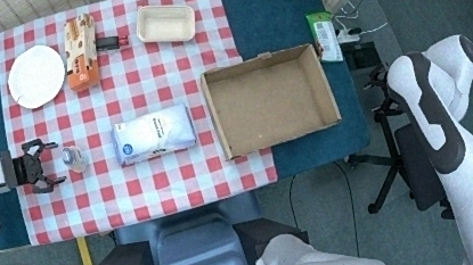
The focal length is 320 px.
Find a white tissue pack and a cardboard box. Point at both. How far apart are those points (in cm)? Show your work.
White tissue pack: at (148, 130), depth ≈ 82.7 cm
Cardboard box: at (294, 82), depth ≈ 104.6 cm
Offset across the image ≈ 44.7 cm
Depth offset = 104.6 − 82.7 = 21.9 cm
Total distance = √(offset across the image² + depth offset²) = √(44.7² + 21.9²) = 49.8 cm
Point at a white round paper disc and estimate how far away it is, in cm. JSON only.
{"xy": [31, 84], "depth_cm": 87.5}
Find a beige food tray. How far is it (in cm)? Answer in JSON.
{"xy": [148, 18], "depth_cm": 99.9}
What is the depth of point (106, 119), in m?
0.903
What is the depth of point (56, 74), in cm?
89.9
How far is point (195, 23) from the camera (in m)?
1.030
